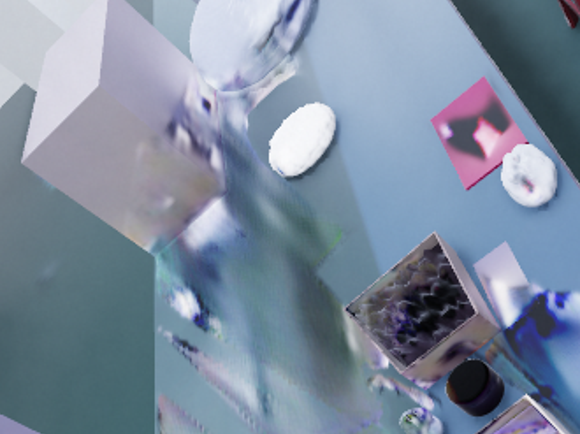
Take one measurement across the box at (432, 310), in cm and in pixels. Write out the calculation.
True size ≈ 19.3 cm
Edge pixels: (383, 353), (470, 278)
Apparent size = √((470 - 383)² + (353 - 278)²) = 115 px
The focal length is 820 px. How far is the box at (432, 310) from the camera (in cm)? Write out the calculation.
Depth = focal length × true size / apparent size = 820 × 19.3 / 115 = 137.6 cm
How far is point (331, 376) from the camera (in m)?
1.507
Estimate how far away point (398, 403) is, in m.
1.360
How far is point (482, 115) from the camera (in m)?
1.609
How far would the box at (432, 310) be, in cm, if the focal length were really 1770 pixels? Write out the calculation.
Depth = focal length × true size / apparent size = 1770 × 19.3 / 115 = 297.1 cm
